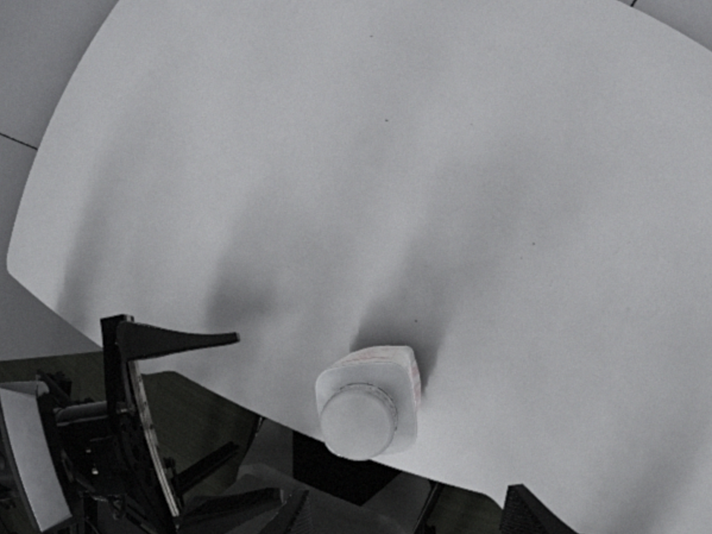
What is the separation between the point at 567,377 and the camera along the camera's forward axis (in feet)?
0.877

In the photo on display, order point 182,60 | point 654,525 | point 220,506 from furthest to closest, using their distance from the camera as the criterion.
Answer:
point 182,60, point 654,525, point 220,506

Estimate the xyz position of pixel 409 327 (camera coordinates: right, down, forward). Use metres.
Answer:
(0.044, 0.050, 0.298)

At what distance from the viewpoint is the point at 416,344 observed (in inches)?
11.63

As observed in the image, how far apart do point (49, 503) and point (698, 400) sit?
49.5cm

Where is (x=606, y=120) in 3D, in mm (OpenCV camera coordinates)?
(239, -147, 283)

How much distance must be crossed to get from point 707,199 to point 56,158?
83.5cm

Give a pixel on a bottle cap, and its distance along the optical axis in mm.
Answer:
(346, 416), 177 mm

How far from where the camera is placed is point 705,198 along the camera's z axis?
0.253 m

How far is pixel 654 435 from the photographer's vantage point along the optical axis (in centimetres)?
24.1

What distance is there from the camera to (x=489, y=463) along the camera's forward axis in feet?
0.890

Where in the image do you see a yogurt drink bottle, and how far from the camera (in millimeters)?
[380, 375], 199 millimeters

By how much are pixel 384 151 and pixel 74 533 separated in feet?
2.155

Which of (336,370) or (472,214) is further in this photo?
(472,214)

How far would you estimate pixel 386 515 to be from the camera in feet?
2.329

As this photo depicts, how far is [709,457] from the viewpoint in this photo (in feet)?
0.720

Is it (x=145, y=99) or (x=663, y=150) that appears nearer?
(x=663, y=150)

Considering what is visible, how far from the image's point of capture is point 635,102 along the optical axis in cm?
27.8

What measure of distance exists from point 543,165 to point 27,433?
0.399 m
